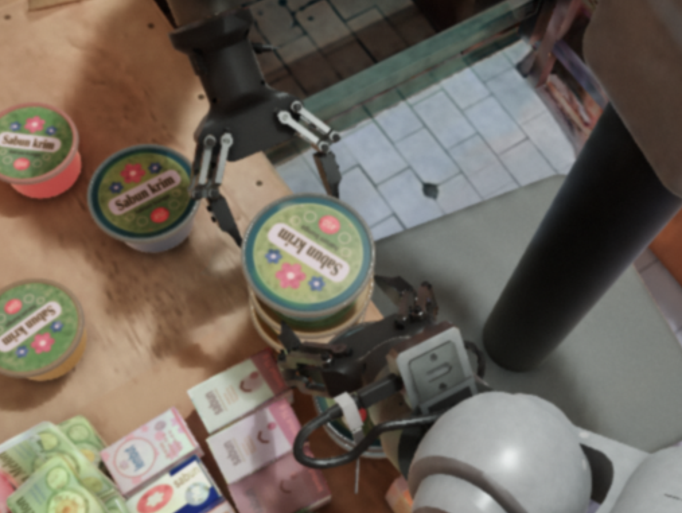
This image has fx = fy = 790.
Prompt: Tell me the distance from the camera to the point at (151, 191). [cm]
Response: about 83.1 cm

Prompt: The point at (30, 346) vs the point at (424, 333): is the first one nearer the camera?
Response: no

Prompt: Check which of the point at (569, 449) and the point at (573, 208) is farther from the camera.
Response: the point at (573, 208)

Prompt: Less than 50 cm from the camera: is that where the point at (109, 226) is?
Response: no

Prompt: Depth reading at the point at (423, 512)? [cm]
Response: about 39.4 cm

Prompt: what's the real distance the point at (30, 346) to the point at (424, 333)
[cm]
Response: about 46.6 cm

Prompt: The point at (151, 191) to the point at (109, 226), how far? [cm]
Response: about 5.5 cm

